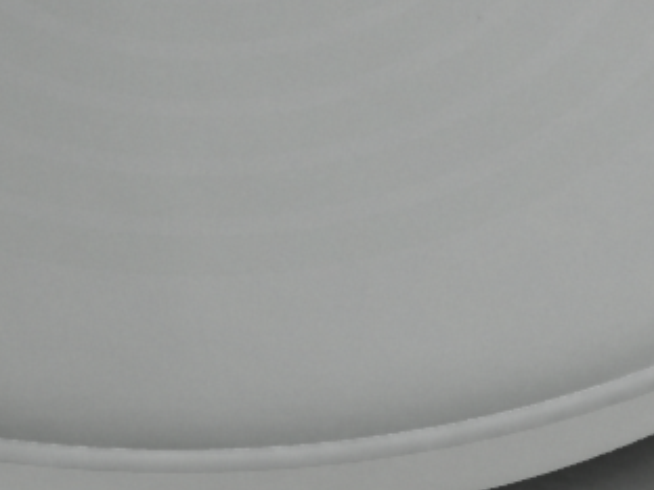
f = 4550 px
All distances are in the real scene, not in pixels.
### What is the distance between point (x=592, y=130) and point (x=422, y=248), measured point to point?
I get 2.1 cm.

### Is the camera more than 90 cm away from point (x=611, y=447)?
no

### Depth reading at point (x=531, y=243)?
Estimated at 40.6 cm.

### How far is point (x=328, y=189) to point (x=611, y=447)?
I get 4.0 cm.

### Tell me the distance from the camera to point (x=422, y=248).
It's about 40.6 cm away.

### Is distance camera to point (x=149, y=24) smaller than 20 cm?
no

